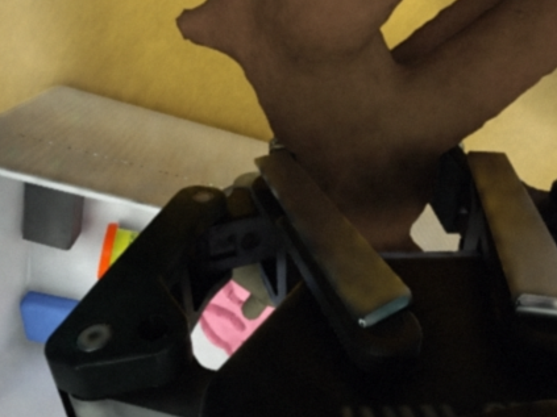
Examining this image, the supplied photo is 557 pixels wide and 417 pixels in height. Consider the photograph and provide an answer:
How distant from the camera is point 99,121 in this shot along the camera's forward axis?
1.051ft

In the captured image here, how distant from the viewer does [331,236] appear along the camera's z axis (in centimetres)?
9.0

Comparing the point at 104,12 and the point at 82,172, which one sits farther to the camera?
the point at 104,12

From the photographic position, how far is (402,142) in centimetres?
13.3

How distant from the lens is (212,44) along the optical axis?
135 mm

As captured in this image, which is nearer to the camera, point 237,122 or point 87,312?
point 87,312

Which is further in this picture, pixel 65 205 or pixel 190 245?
pixel 65 205

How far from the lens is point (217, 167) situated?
31.3 cm

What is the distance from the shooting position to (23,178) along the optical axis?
230mm

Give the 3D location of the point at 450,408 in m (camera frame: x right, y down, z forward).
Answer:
(0.025, 0.029, 0.069)

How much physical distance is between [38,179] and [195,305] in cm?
15.8

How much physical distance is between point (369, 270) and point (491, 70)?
0.256 ft

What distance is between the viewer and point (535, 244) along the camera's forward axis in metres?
0.09

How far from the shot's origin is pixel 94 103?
347 mm

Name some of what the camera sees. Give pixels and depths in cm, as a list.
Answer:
- brown toy animal [378, 132]: 13.2 cm

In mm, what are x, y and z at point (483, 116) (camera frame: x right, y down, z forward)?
(59, -27, 131)

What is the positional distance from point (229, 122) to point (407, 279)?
0.31m

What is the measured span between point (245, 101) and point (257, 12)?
257 mm
